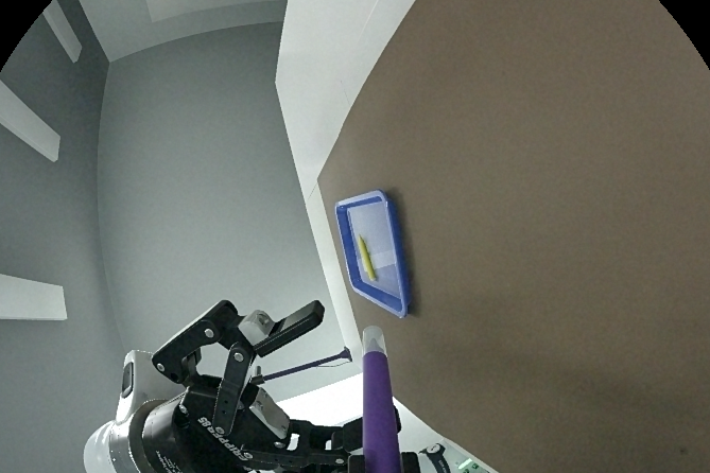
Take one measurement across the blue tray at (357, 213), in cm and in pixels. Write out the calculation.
Real span ≈ 26.3 cm
Edges: (361, 194), (386, 309)
Span in pixels = √((386 − 361)² + (309 − 194)²) = 118 px
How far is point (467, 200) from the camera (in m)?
0.345
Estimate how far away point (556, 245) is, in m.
0.235
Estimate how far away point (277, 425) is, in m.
0.148
